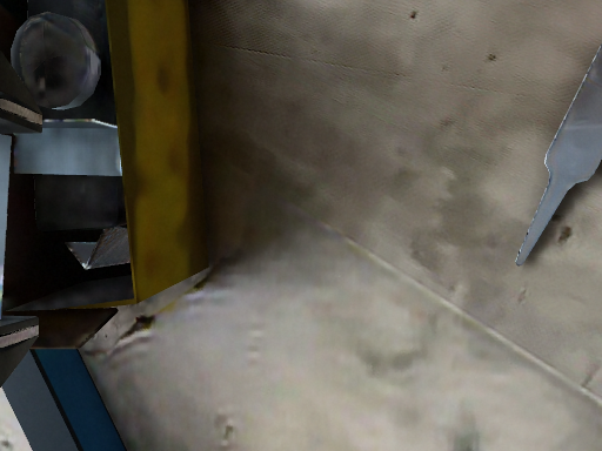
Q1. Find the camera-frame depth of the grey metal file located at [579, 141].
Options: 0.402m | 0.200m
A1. 0.200m

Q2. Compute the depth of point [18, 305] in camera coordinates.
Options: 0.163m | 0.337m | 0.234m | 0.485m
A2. 0.234m

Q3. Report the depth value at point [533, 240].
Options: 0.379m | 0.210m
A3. 0.210m

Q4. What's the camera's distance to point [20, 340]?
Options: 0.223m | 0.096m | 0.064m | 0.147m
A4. 0.147m

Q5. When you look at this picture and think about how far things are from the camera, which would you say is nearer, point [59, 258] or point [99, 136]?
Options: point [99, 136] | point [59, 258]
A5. point [99, 136]

